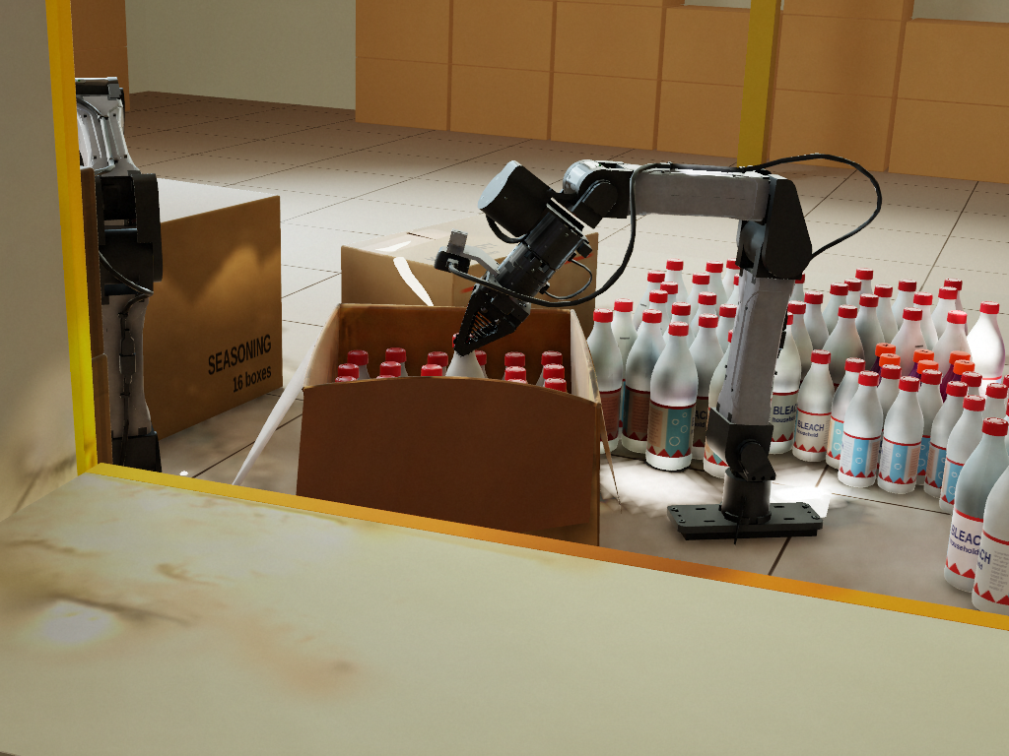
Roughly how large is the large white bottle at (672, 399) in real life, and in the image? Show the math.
Actual span ~ 19.8 cm
Opposite edges: (666, 469), (678, 336)
Span in pixels = sqrt((678 - 666)**2 + (469 - 336)**2) = 134 px
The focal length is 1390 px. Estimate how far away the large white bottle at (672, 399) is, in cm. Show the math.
Depth = focal length * actual span / span in pixels = 1390 * 19.8 / 134 = 205.4 cm
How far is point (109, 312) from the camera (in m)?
1.588
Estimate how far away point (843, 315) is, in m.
2.138
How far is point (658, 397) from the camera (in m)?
2.025
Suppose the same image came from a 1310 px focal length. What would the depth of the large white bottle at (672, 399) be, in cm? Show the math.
Depth = focal length * actual span / span in pixels = 1310 * 19.8 / 134 = 193.6 cm
